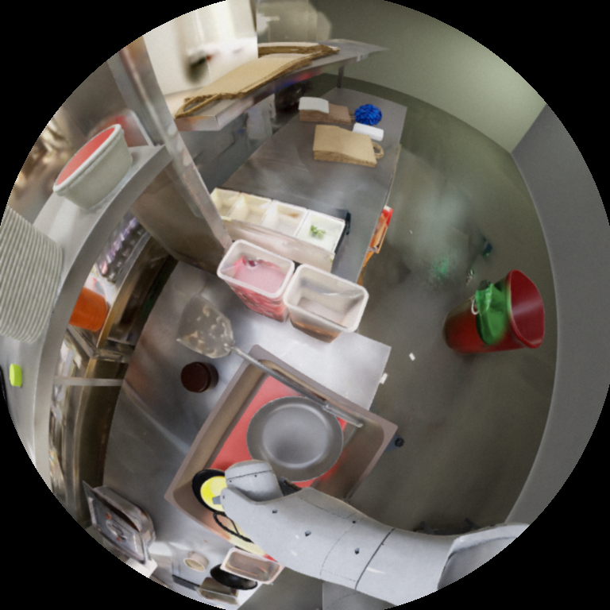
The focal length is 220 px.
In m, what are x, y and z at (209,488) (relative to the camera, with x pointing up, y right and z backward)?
(-0.469, -0.245, -0.377)

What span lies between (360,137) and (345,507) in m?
1.211

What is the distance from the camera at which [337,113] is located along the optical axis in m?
0.865

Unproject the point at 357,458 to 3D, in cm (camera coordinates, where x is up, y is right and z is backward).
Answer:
(-37.4, 12.9, -42.6)

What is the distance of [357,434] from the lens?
0.510 m

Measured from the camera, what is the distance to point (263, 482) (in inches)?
8.59

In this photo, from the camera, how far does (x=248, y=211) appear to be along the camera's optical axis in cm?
64.9

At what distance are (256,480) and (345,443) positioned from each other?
0.382 meters

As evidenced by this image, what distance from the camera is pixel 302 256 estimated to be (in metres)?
0.491

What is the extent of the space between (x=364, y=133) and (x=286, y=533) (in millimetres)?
1321

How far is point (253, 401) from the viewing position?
0.547 metres

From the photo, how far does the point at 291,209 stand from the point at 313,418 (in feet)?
1.924

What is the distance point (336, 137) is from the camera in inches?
29.10

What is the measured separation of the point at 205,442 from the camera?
40.9cm

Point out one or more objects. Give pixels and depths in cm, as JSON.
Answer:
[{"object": "metal utensil", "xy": [209, 321], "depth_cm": 39.2}, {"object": "tub", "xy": [106, 165], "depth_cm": 11.2}, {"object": "paper bags", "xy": [245, 75], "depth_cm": 19.4}, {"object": "clear container", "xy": [334, 307], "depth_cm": 55.4}]

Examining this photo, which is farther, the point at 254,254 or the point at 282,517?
the point at 254,254

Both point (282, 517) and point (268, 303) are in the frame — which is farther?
point (268, 303)
